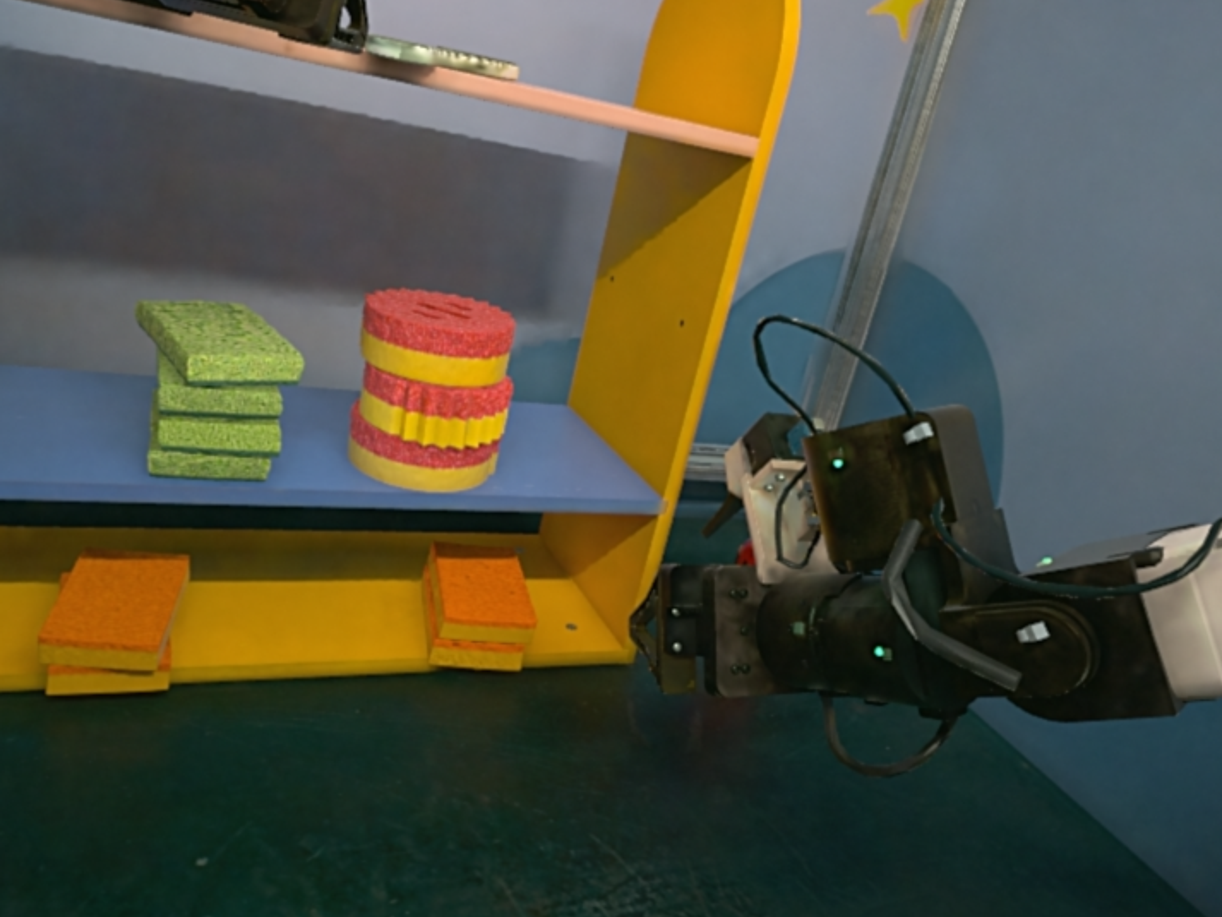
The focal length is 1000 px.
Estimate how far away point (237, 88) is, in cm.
79.0
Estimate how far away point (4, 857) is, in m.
0.504
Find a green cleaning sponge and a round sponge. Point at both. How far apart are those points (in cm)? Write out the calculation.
Green cleaning sponge: at (211, 352), depth: about 58.2 cm
Round sponge: at (389, 408), depth: about 64.6 cm
Difference in the image plane: about 9.6 cm
Depth difference = 64.6 - 58.2 = 6.4 cm
Distance = sqrt(difference in the image plane^2 + depth difference^2) = sqrt(9.6^2 + 6.4^2) = 11.5 cm
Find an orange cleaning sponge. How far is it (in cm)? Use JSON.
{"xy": [103, 623], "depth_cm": 61.3}
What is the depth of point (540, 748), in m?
0.675
